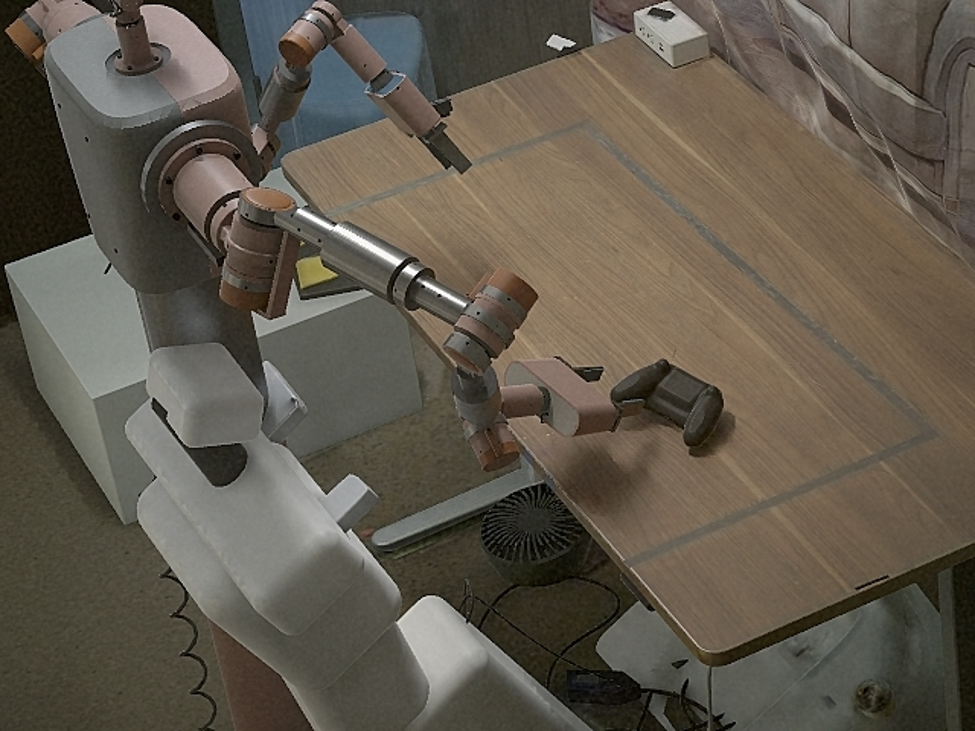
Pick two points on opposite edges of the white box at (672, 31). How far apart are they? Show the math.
Physical size: about 8.5 cm
Edges: (655, 53), (687, 15)
Size in the image = sqrt((687 - 655)^2 + (53 - 15)^2) = 50 px
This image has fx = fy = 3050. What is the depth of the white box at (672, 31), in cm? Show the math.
Depth = focal length * physical size / size in the image = 3050 * 8.5 / 50 = 518.5 cm
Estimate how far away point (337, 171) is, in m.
4.960
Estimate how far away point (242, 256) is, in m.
3.910
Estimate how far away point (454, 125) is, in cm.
503.4
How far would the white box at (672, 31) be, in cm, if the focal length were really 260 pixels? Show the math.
Depth = focal length * physical size / size in the image = 260 * 8.5 / 50 = 44.2 cm
